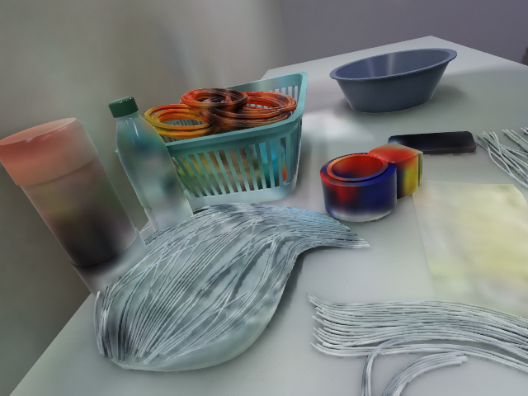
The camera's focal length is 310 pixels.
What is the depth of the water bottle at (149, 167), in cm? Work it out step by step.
Actual size: about 17.9 cm
Edge pixels: (117, 99), (177, 225)
Size in the image = sqrt((177 - 117)^2 + (225 - 99)^2) = 140 px
Depth = focal length * actual size / size in the image = 310 * 17.9 / 140 = 39.6 cm
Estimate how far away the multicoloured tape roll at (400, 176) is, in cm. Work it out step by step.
Actual size: about 14.6 cm
Edge pixels: (323, 197), (422, 170)
Size in the image = sqrt((422 - 323)^2 + (197 - 170)^2) = 103 px
Depth = focal length * actual size / size in the image = 310 * 14.6 / 103 = 43.9 cm
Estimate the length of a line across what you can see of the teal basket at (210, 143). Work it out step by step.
Actual size: about 19.9 cm
Edge pixels: (173, 158), (301, 133)
Size in the image = sqrt((301 - 173)^2 + (158 - 133)^2) = 130 px
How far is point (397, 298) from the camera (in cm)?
30.6
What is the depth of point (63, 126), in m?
0.301
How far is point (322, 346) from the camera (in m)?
0.281
